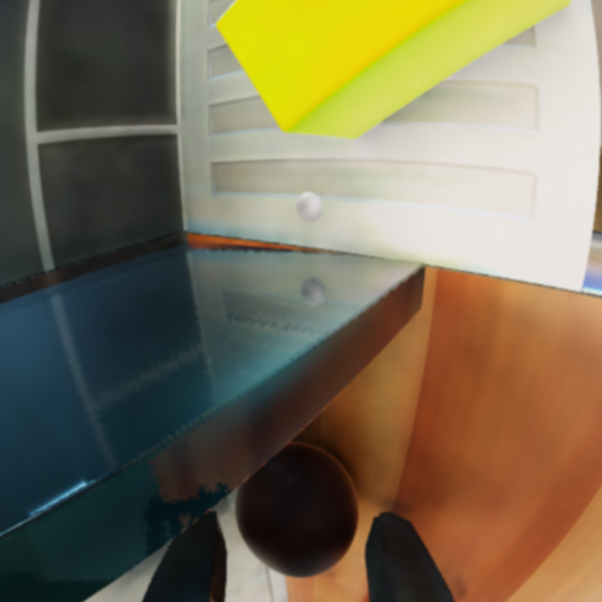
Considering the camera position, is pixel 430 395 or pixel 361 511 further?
pixel 361 511

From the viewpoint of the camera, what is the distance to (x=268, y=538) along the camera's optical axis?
8.6 centimetres

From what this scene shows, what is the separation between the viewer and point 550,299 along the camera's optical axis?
0.215 feet

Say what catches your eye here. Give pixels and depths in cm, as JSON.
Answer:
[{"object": "dark red egg", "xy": [273, 521], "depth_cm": 8.5}, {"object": "yellow rectangular block", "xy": [352, 15], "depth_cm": 4.2}]

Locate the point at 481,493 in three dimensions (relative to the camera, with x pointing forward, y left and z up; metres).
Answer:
(0.089, -0.053, -0.057)

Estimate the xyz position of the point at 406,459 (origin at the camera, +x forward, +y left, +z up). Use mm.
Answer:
(100, -32, -48)

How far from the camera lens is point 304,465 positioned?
0.093 m

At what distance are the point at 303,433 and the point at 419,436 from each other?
0.042m

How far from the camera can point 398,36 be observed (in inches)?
1.57

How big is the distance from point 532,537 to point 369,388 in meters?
0.076

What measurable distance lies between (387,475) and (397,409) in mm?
28

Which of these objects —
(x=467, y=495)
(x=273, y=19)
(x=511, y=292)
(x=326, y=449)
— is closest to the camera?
(x=273, y=19)

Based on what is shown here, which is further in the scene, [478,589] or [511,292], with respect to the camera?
[478,589]

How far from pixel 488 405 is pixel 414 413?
2.1cm

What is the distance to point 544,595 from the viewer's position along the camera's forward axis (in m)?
0.086

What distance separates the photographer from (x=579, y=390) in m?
0.066

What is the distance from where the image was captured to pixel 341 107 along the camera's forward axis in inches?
2.17

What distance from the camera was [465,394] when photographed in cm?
8.3
